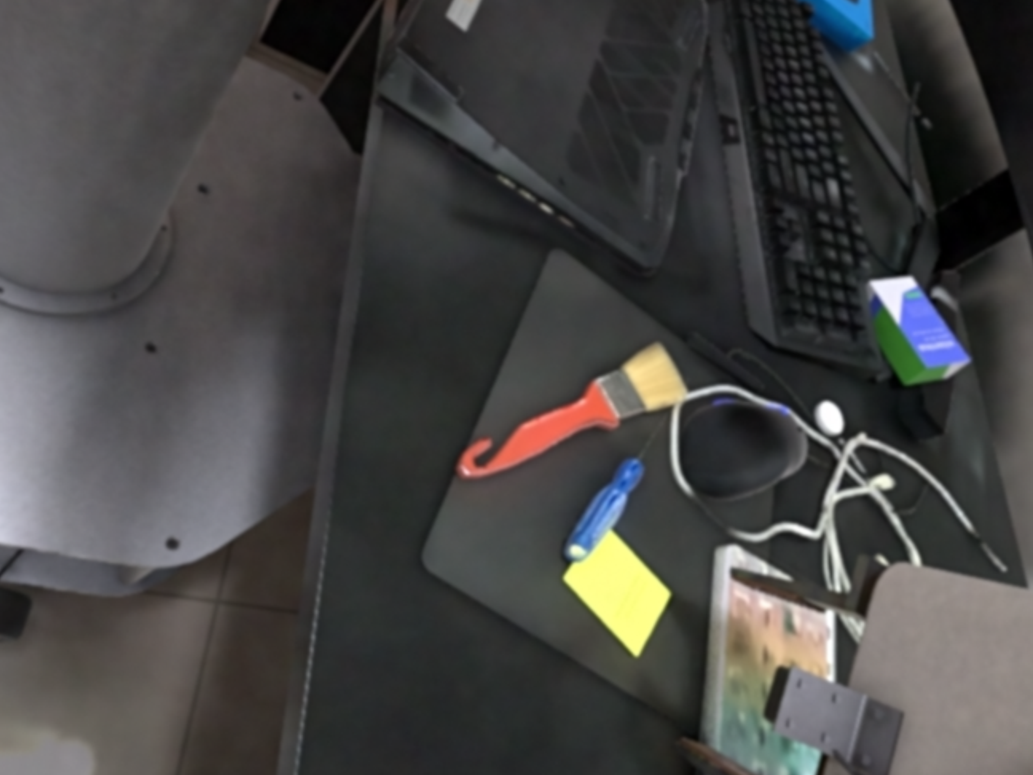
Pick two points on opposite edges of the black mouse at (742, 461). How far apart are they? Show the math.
Real size ≈ 6.6 cm
Opposite edges: (742, 401), (742, 497)
Size in the image = 497 − 401 = 96 px
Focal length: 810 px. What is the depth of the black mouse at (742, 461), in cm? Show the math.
Distance from the camera = focal length × real size ÷ size in the image = 810 × 6.6 ÷ 96 = 55.7 cm
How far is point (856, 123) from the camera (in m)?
0.950
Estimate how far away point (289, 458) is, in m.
0.807
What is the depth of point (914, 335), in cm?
74.8
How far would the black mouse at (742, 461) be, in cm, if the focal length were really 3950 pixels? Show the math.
Distance from the camera = focal length × real size ÷ size in the image = 3950 × 6.6 ÷ 96 = 271.6 cm
